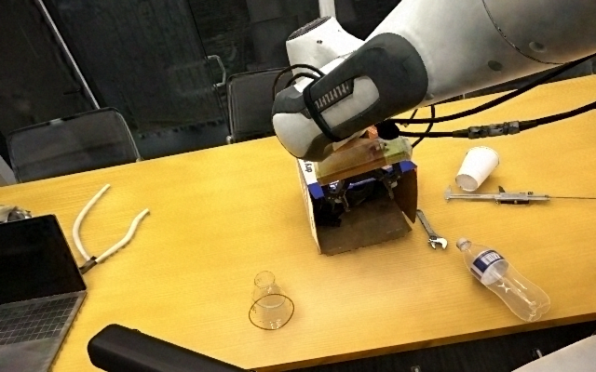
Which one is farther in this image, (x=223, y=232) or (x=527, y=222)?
(x=223, y=232)

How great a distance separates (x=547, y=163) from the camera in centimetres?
100.3

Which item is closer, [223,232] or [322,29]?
[322,29]

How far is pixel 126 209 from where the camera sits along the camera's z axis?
118.8cm

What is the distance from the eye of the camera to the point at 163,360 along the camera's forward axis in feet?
0.899

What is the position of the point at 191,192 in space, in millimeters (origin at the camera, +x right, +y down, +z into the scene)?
(-356, 23, 1199)

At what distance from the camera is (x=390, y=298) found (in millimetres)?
748

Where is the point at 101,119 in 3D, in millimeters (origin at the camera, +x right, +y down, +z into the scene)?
(-843, -285, 1537)

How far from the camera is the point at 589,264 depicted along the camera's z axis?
73.1 centimetres

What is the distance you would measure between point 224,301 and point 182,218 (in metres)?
0.376

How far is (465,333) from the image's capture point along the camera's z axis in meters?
0.664

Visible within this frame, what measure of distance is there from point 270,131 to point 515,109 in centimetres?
93.0

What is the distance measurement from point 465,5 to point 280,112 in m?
0.236

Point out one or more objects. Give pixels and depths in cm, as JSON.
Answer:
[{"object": "silver caliper", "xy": [519, 198], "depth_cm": 89.2}, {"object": "silver wrench", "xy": [437, 241], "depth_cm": 83.6}, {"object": "clear plastic cup", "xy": [273, 298], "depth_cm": 80.1}, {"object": "clear plastic bottle", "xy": [495, 271], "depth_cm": 68.7}, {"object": "white paper cup", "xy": [480, 162], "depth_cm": 94.8}]

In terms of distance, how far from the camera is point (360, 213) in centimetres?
96.0

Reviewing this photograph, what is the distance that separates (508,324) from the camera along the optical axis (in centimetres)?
66.3

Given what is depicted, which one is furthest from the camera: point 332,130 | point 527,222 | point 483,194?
point 483,194

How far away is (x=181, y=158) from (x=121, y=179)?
0.755ft
